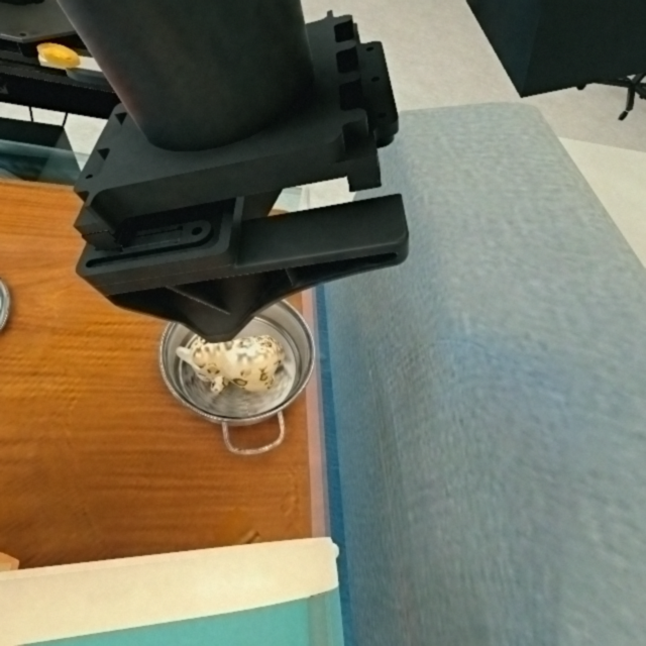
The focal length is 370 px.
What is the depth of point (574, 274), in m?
0.236
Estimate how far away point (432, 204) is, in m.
0.308
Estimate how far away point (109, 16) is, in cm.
7.8
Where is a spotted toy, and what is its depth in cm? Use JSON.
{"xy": [266, 353], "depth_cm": 24.0}
